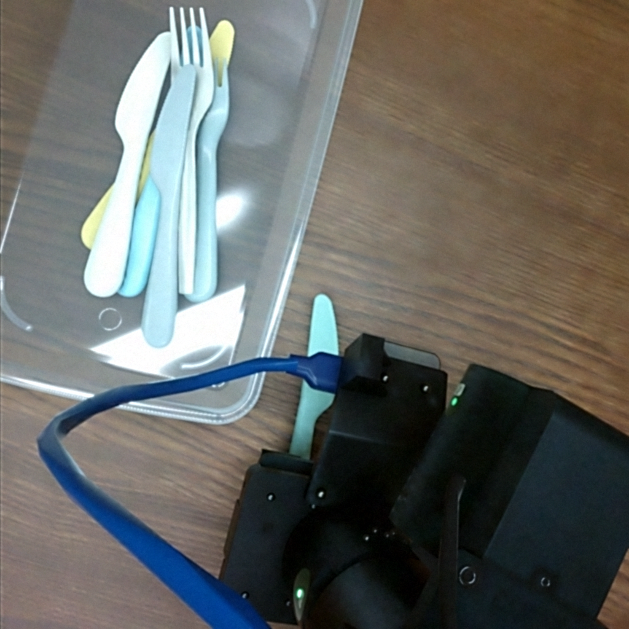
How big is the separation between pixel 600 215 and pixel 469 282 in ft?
0.364

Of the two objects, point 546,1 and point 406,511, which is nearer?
point 406,511

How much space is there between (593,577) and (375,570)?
7.4 centimetres

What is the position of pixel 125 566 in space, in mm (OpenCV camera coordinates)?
(-115, 153, 381)

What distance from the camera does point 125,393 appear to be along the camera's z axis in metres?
0.226

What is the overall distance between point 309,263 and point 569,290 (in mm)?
184

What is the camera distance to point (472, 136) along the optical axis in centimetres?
43.6

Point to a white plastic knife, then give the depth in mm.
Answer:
(104, 252), 373 mm

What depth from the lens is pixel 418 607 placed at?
16.2cm

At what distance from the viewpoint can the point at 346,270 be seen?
1.363ft

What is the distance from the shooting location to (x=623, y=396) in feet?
1.439

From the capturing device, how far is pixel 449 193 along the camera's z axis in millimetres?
430

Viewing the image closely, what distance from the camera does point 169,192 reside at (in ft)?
1.234

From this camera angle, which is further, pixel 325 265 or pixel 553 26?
pixel 553 26

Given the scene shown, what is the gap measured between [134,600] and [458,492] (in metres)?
0.288

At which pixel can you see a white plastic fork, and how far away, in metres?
(185, 268), 0.385 metres

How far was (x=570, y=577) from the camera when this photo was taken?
163 millimetres

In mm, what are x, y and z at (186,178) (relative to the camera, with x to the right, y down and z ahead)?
(-78, -83, 380)

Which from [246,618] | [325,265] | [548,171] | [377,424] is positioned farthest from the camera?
[548,171]
